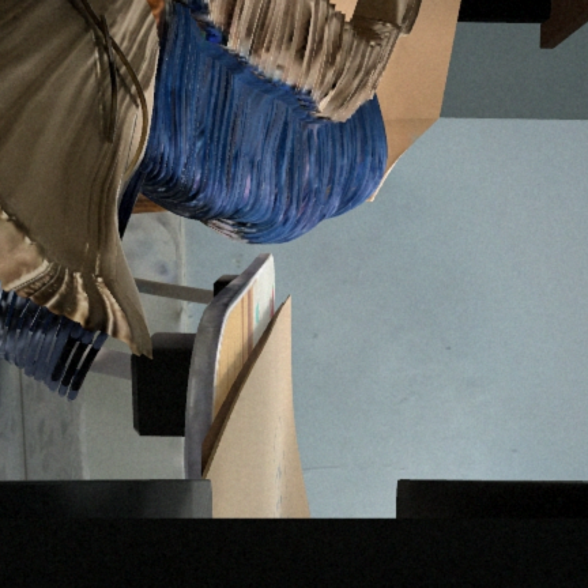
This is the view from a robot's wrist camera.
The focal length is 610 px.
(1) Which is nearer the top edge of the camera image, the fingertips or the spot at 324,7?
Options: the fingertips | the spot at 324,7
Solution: the spot at 324,7
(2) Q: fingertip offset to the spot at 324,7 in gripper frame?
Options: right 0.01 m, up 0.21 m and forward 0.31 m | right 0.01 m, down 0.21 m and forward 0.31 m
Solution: right 0.01 m, up 0.21 m and forward 0.31 m
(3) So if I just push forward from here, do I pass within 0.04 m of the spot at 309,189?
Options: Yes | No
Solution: No
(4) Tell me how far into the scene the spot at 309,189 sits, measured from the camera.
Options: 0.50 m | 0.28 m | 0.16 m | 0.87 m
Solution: 0.50 m
